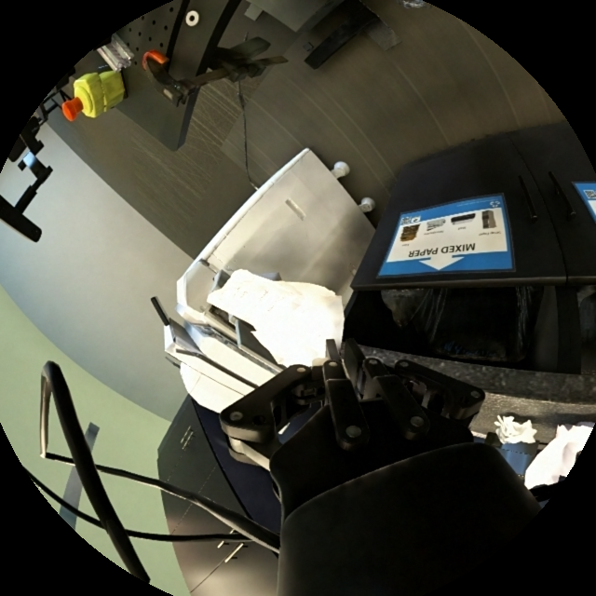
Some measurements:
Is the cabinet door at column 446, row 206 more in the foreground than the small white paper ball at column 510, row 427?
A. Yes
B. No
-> B.
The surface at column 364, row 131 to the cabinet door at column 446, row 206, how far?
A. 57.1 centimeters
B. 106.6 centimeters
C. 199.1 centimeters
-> A.
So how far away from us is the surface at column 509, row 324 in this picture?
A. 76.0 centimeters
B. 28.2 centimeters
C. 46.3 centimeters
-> C.
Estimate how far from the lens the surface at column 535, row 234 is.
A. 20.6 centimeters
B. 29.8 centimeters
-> A.
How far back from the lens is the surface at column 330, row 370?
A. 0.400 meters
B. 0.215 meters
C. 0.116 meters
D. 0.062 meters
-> C.
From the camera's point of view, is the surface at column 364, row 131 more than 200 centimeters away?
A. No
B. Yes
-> A.
